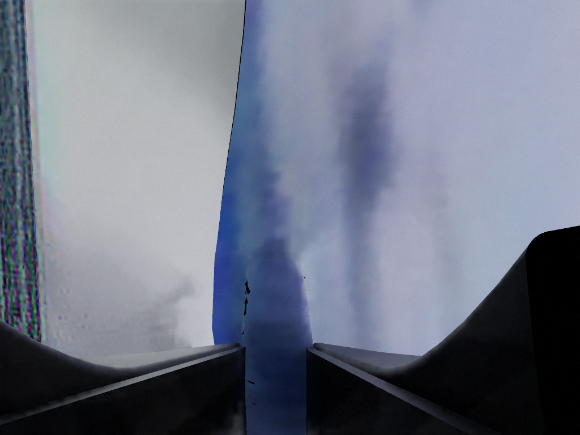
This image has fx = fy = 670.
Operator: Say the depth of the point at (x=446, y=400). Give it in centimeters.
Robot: 2.5
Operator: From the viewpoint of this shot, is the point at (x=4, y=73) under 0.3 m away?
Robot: yes
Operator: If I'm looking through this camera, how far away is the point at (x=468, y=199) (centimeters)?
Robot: 12.9
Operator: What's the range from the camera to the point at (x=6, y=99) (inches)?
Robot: 8.1
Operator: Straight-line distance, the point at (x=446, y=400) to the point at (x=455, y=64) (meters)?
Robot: 0.111
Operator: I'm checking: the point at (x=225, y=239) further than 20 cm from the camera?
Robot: no
